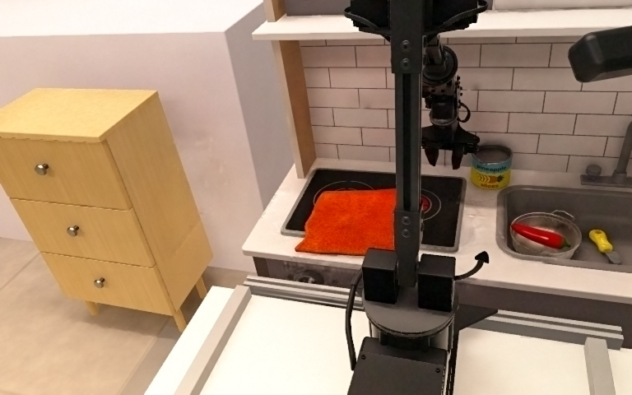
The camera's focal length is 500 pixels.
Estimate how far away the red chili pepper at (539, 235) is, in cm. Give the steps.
Real size ≈ 9.0 cm
Edge pixels: (511, 226), (571, 246)
Apparent size = √((571 - 511)² + (246 - 226)²) = 63 px
Distance from the camera = focal length × real size / apparent size = 500 × 9.0 / 63 = 71.4 cm
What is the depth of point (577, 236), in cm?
74.8
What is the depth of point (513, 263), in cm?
69.3
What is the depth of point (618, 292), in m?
0.63
